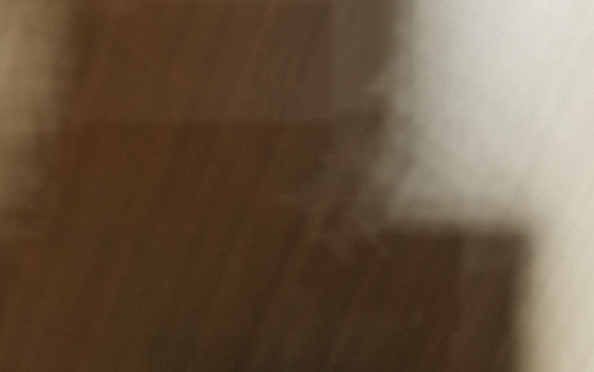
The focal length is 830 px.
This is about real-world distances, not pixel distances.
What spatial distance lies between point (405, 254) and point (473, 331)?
20 millimetres

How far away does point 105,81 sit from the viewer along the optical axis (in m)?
0.14

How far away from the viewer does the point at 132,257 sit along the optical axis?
15.0 centimetres

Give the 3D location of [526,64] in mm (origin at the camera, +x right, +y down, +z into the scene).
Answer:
(39, -21, 143)

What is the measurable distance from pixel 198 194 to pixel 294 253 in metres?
0.02

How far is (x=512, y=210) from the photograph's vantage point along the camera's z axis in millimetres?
149

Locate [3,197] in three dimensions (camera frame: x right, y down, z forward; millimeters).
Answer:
(-52, 2, 147)

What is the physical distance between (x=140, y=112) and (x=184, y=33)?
1.6cm

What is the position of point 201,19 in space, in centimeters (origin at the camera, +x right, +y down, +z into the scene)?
(-1.6, -2.8, 14.1)

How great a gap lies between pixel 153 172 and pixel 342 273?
0.04m

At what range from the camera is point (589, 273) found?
152mm

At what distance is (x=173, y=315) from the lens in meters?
0.15

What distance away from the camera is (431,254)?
0.15 metres

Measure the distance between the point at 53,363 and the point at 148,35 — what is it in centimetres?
6.3

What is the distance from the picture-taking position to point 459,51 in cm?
14.3

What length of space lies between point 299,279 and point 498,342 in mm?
39

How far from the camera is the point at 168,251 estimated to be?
150mm

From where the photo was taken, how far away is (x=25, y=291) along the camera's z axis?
0.495ft
